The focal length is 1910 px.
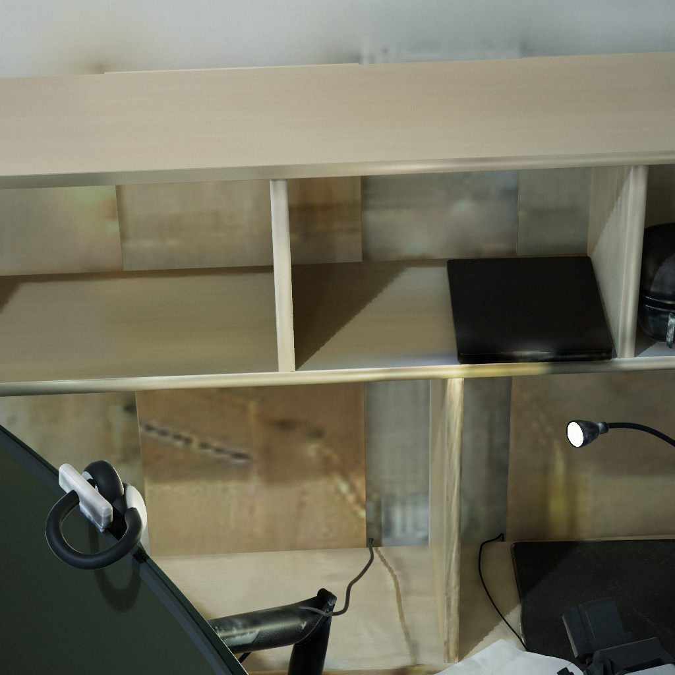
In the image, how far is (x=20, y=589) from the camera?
209.2 centimetres

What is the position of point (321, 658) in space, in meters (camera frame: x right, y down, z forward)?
(-0.019, 0.373, 2.213)

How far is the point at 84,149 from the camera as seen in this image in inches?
82.83

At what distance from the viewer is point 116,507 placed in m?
1.89

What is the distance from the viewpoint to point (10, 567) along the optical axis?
209.4cm

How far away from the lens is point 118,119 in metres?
2.16

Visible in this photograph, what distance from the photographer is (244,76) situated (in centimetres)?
225.1

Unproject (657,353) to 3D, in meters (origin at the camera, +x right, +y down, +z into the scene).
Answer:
(0.375, 0.019, 2.234)

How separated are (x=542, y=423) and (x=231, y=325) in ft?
1.65

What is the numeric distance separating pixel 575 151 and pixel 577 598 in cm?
74.8

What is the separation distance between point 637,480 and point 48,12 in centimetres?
102.6

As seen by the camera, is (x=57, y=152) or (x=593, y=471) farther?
(x=593, y=471)

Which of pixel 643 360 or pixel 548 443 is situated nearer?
pixel 643 360

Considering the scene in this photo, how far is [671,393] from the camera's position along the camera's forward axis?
2555mm

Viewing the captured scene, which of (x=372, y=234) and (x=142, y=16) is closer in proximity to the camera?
(x=142, y=16)

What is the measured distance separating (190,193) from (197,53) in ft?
0.58

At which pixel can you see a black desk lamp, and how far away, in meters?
[579, 430], 2.129 meters

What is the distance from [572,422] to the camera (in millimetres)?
2142
